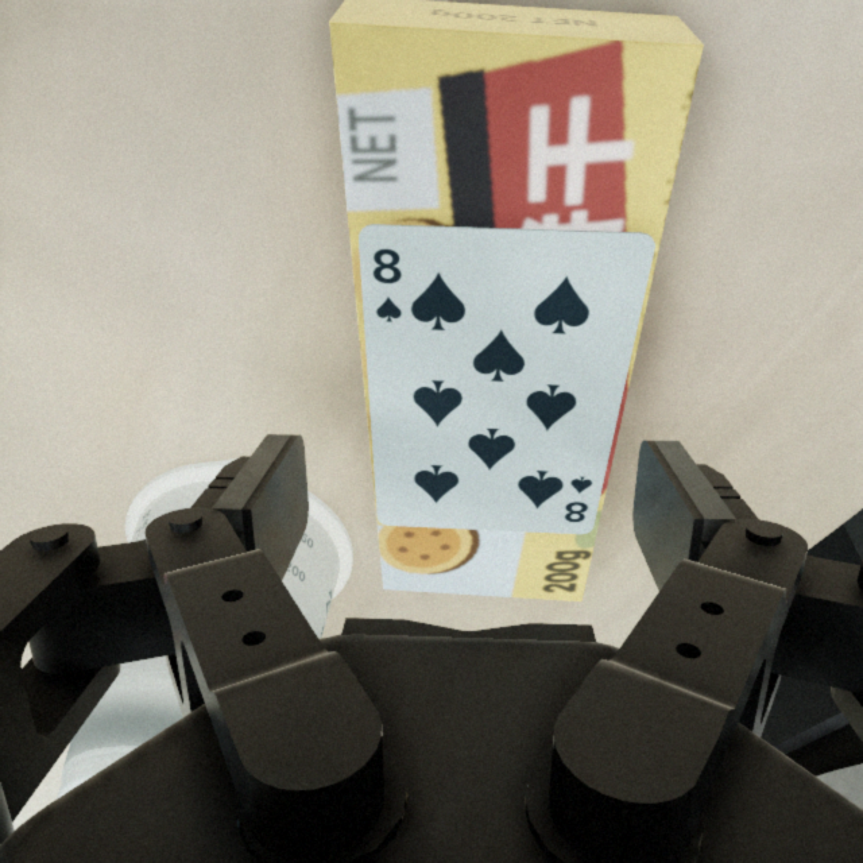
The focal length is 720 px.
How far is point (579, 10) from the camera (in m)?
0.134
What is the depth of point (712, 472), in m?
0.140
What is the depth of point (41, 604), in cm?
9.4
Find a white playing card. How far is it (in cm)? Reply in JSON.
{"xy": [495, 387], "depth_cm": 16.2}
